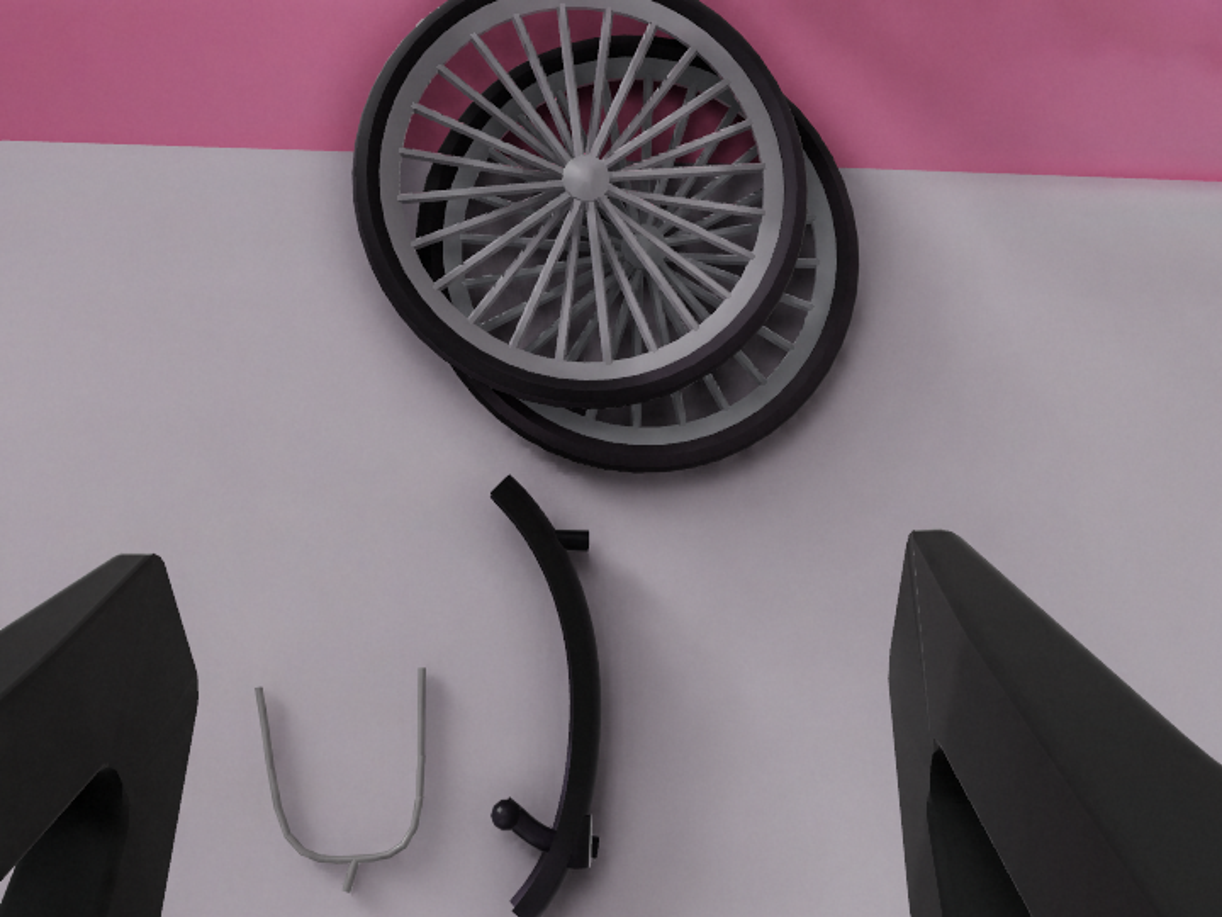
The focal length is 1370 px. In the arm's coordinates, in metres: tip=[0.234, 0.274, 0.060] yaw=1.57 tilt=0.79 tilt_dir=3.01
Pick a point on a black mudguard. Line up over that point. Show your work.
Black mudguard: at (557, 860)
Spot straight below the gripper: (497, 622)
Gap right in the picture ≈ 0.008 m
Gap up in the picture ≈ -0.034 m
Picture right, in the arm's axes = (cos(yaw), sin(yaw)) = (cos(1.57), sin(1.57)) = (0.001, 1.000)
Picture up, in the arm's axes = (-sin(yaw), cos(yaw)) = (-1.000, 0.001)
Move = gap right * picture right + gap up * picture up = 0.008 * (0.001, 1.000) + (-0.034) * (-1.000, 0.001) = (0.034, 0.008) m
Goal = tip + move = (0.234, 0.274) + (0.034, 0.008) = (0.268, 0.282) m
Length of the move = sqrt(0.034^2 + 0.008^2) = 0.035 m
Lined up to begin with (within 0.02 m)? 0.035 >= 0.02, so no
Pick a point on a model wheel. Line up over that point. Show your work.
Model wheel: at (762, 289)
Spot straight below the gripper: (497, 622)
Gap right in the picture ≈ 0.039 m
Gap up in the picture ≈ 0.051 m
Picture right, in the arm's axes = (cos(yaw), sin(yaw)) = (cos(1.57), sin(1.57)) = (0.001, 1.000)
Picture up, in the arm's axes = (-sin(yaw), cos(yaw)) = (-1.000, 0.001)
Move = gap right * picture right + gap up * picture up = 0.039 * (0.001, 1.000) + 0.051 * (-1.000, 0.001) = (-0.051, 0.039) m
Goal = tip + move = (0.234, 0.274) + (-0.051, 0.039) = (0.183, 0.313) m
Length of the move = sqrt((-0.051)^2 + 0.039^2) = 0.064 m
Lined up to begin with (within 0.02 m)? 0.064 >= 0.02, so no
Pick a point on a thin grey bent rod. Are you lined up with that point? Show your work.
Thin grey bent rod: at (265, 736)
Spot straight below the gripper: (497, 622)
Gap right in the picture ≈ -0.034 m
Gap up in the picture ≈ -0.017 m
Picture right, in the arm's axes = (cos(yaw), sin(yaw)) = (cos(1.57), sin(1.57)) = (0.001, 1.000)
Picture up, in the arm's axes = (-sin(yaw), cos(yaw)) = (-1.000, 0.001)
Move = gap right * picture right + gap up * picture up = -0.034 * (0.001, 1.000) + (-0.017) * (-1.000, 0.001) = (0.017, -0.034) m
Goal = tip + move = (0.234, 0.274) + (0.017, -0.034) = (0.251, 0.240) m
Length of the move = sqrt(0.017^2 + (-0.034)^2) = 0.038 m
Lined up (within 0.02 m)? 0.038 >= 0.02, so no
